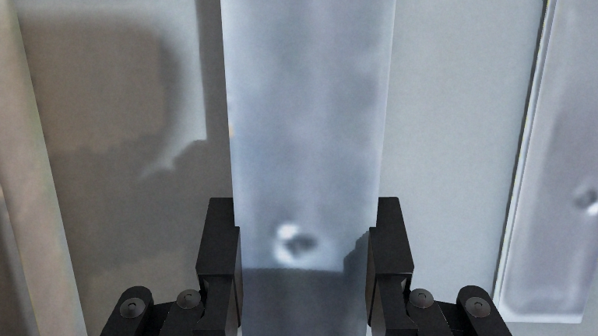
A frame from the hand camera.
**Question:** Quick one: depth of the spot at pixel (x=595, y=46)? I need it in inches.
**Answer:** 5.5 in

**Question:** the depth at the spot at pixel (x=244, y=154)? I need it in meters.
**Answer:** 0.110 m

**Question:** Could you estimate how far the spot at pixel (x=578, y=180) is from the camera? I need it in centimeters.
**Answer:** 15.7 cm

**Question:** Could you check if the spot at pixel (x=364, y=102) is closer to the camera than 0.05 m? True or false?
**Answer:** false

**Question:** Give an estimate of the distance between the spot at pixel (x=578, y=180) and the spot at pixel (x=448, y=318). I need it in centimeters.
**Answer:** 7.5 cm

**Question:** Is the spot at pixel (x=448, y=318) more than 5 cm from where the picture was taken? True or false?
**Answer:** true

